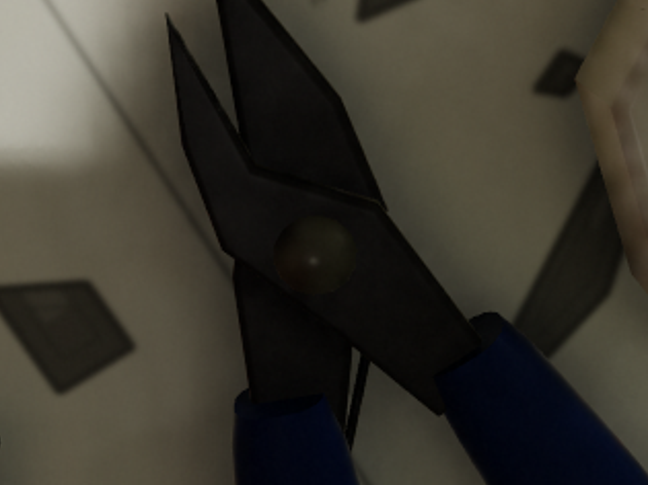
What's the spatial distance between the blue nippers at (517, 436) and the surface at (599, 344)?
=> 13 mm
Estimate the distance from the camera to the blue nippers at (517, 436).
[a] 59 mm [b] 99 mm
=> [b]
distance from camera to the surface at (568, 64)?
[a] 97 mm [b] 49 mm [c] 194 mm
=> [a]
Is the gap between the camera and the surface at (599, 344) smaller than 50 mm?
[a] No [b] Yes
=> [a]
